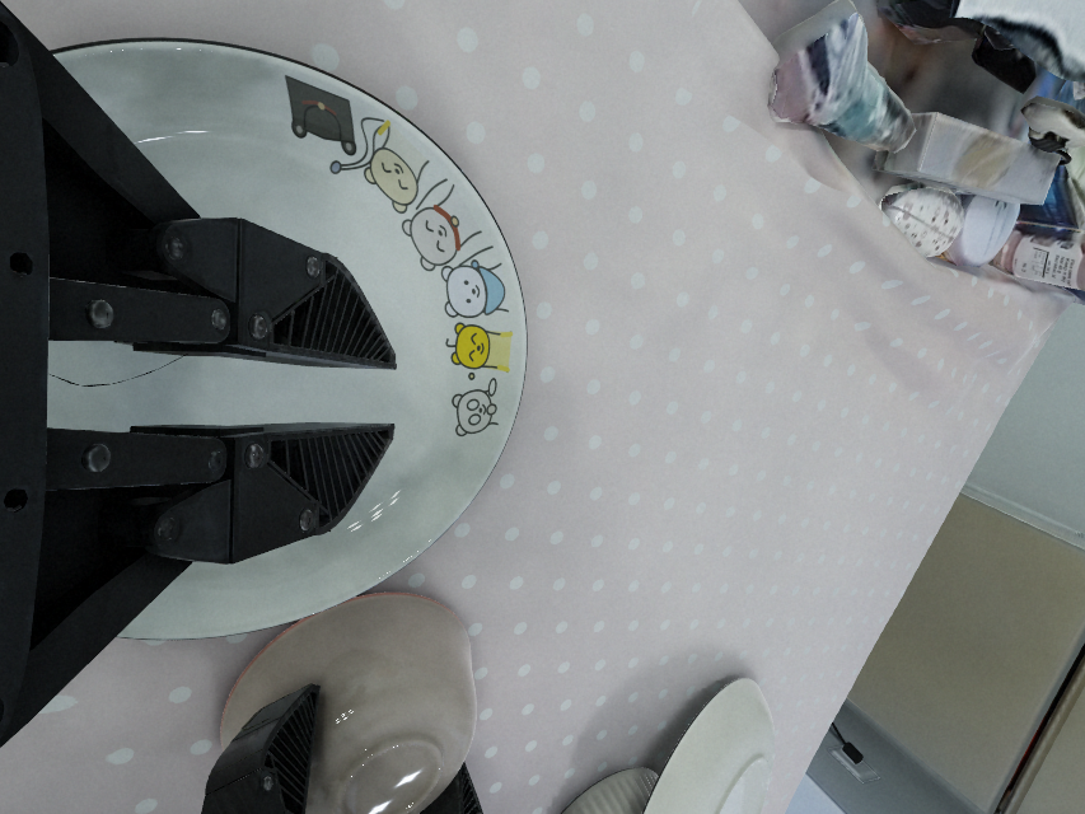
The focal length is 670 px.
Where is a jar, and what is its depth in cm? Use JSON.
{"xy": [1083, 261], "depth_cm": 48.4}
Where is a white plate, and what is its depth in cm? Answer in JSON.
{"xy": [740, 742], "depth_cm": 49.7}
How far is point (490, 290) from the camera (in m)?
0.28
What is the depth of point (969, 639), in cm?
133.7
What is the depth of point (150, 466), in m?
0.10
